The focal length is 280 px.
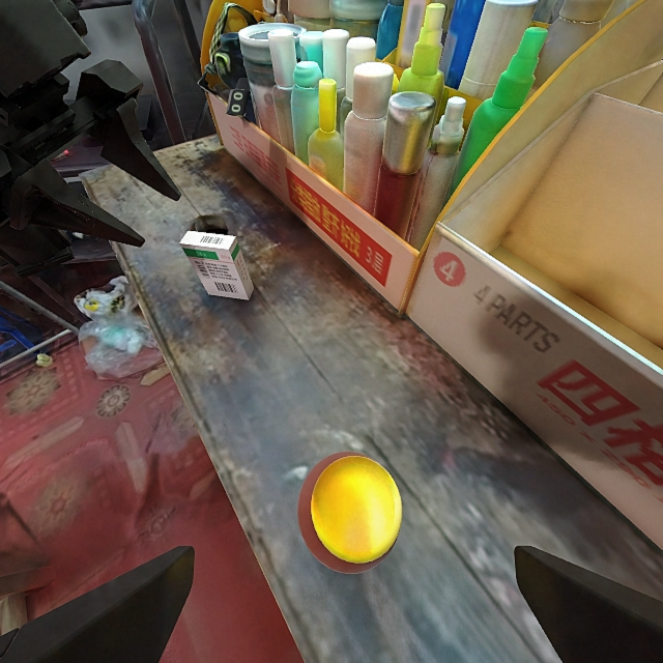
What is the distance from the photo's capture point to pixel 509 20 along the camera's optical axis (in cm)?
21.6

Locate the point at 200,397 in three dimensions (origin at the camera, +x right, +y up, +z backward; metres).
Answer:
(-0.129, -0.065, -0.277)

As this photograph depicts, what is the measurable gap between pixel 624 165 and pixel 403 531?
34.2cm

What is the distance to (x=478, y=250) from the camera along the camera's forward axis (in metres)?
0.208

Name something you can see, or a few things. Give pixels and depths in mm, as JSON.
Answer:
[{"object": "desktop organizer", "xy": [336, 220], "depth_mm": 342}, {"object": "white medicine box", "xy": [221, 257], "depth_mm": 287}]

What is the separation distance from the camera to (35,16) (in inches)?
6.21

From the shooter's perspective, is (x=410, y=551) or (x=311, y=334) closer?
(x=410, y=551)

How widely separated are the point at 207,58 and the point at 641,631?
2.211 ft

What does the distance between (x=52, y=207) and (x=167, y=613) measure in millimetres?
280

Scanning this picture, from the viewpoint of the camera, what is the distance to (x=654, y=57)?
25.2 centimetres

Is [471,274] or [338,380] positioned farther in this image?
[338,380]

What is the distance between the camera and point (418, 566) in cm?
20.7

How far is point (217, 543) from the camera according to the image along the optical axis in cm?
84.0

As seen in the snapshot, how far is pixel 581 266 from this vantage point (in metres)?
0.288

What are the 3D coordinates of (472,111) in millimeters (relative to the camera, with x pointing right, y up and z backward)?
(131, 204, -261)

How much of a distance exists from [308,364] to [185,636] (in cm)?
95.7

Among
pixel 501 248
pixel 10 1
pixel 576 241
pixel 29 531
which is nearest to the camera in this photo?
pixel 10 1

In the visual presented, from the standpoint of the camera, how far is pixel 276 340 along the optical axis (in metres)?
0.312
